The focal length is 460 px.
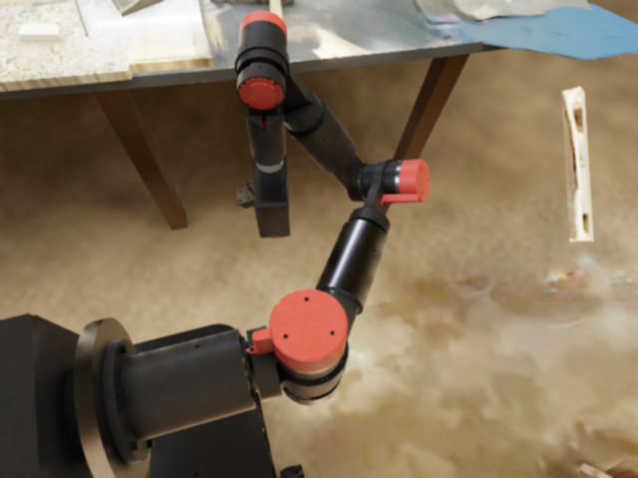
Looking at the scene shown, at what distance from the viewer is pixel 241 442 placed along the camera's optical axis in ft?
3.872

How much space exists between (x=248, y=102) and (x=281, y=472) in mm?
1178

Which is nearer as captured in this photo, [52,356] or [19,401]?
[19,401]

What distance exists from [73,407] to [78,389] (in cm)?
4.3

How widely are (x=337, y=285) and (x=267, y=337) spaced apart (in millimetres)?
159

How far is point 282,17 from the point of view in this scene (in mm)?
889

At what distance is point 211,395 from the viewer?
0.429 meters

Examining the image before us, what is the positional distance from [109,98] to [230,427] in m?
0.856

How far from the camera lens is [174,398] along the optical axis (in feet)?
1.390

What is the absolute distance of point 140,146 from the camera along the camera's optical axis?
48.04 inches

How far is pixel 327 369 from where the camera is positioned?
442 mm

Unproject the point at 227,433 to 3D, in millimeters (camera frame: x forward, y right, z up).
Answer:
(1186, -235, -502)

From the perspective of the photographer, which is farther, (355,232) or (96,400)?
(355,232)

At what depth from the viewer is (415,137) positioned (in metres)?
1.498

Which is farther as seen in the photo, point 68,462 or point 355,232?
point 355,232

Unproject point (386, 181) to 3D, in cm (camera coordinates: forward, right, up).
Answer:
(67.8, 9.9, 8.4)

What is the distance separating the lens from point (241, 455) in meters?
1.169
